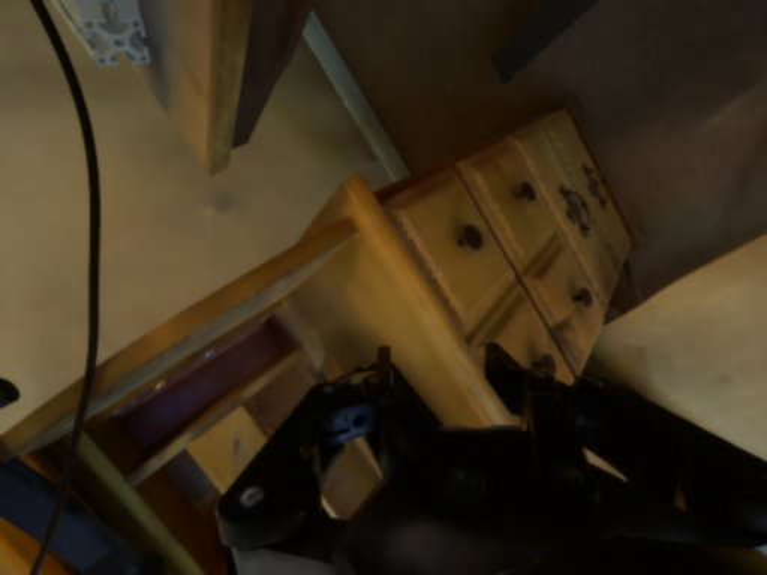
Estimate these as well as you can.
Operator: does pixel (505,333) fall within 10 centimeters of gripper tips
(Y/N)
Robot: N
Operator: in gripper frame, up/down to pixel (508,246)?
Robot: up by 5.4 centimeters
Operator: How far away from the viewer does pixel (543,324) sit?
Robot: 40.4 centimeters
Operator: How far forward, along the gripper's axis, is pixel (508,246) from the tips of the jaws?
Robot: 24.5 centimeters
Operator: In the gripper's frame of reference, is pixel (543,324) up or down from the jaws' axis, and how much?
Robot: down by 5.6 centimeters
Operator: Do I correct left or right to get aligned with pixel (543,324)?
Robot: right
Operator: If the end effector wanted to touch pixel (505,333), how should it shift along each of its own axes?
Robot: right by 11.7 centimeters / down by 4.8 centimeters / forward by 17.2 centimeters
